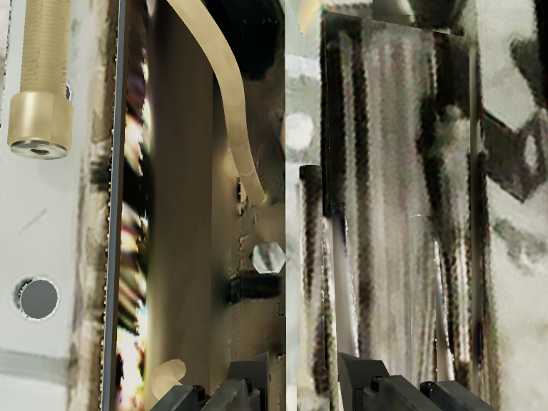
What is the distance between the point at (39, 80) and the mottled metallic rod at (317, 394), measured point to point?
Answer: ~18.4 centimeters.
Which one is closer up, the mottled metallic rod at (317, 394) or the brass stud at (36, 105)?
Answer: The brass stud.
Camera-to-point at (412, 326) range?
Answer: ~28.4 centimeters.
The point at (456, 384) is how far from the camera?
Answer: ~14.3 centimeters.
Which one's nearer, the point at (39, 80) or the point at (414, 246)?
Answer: The point at (39, 80).
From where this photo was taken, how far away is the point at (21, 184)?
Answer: ~23.1 centimeters.
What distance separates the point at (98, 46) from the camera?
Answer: ~24.0 centimeters.
